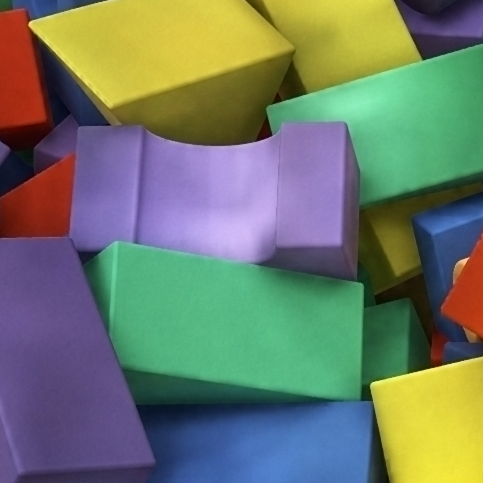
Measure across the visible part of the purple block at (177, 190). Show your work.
True span ~ 7.8 cm
Edge pixels: (73, 184), (358, 202)
Span in the image = sqrt((358 - 73)**2 + (202 - 184)**2) = 286 px
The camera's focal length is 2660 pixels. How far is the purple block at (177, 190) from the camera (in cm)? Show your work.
Depth = focal length * true span / span in the image = 2660 * 7.8 / 286 = 72.5 cm
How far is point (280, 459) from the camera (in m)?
0.72
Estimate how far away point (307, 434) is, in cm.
72.3
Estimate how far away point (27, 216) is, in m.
0.78
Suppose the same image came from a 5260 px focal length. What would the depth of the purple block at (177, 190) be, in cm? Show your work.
Depth = focal length * true span / span in the image = 5260 * 7.8 / 286 = 143.5 cm
